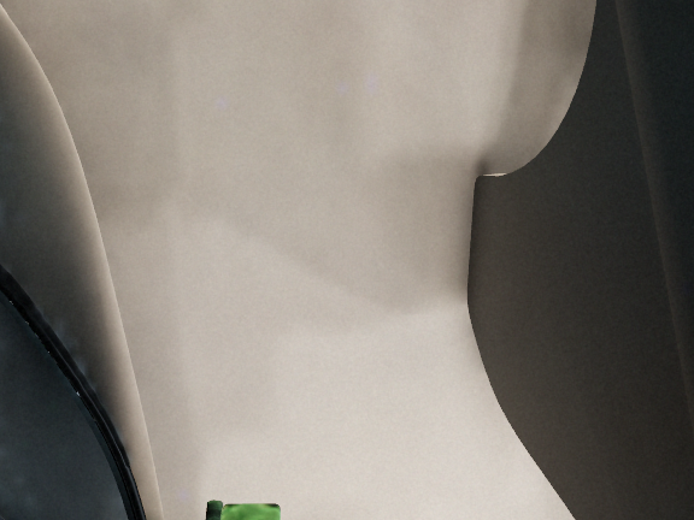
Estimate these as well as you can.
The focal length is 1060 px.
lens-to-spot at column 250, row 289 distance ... 19.8 cm
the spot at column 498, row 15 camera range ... 18.9 cm
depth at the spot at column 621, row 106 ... 15.4 cm
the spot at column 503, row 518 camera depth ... 24.4 cm
